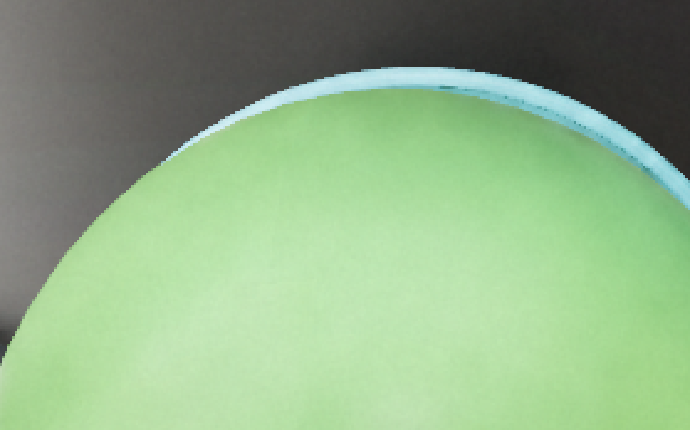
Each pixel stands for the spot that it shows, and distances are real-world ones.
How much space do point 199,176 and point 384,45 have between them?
0.113 m

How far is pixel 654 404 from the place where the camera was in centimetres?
12.6

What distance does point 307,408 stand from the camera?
0.397 feet

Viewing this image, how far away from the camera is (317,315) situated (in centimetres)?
12.4

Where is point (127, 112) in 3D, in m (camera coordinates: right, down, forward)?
(-0.033, -0.015, 0.252)

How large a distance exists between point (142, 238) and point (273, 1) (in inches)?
4.60

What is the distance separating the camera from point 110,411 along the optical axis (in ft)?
0.417

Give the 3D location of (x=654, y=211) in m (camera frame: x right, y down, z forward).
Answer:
(0.026, 0.000, 0.141)

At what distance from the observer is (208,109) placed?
0.824 ft

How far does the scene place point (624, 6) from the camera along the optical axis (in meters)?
0.247

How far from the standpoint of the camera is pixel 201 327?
0.126 meters

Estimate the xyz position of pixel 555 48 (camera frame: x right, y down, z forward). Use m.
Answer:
(0.031, -0.025, 0.249)

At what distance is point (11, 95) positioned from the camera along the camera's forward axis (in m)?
0.251

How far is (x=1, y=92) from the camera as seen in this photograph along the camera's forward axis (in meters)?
0.251
